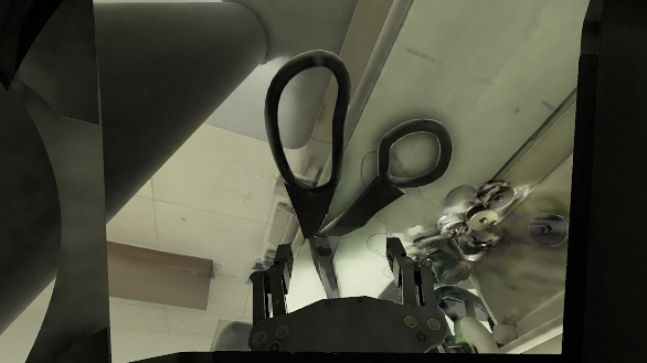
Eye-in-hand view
What's the horizontal offset of the bobbin at pixel (457, 231) from the tool tip in this view? Give it in mm. Tell me briefly.
Answer:
Probably 92mm right.
What's the horizontal offset of the spot at (351, 223) from the tool tip in this view? Give it in mm. Tell me briefly.
Answer:
Probably 10mm right.
What's the horizontal offset of the spot at (123, 85) from the tool tip in this view? Give it in mm. Tell me briefly.
Answer:
Probably 135mm left.
What's the horizontal offset of the spot at (490, 180) from the tool tip in this view? Give it in mm. Tell me briefly.
Answer:
Probably 105mm right.
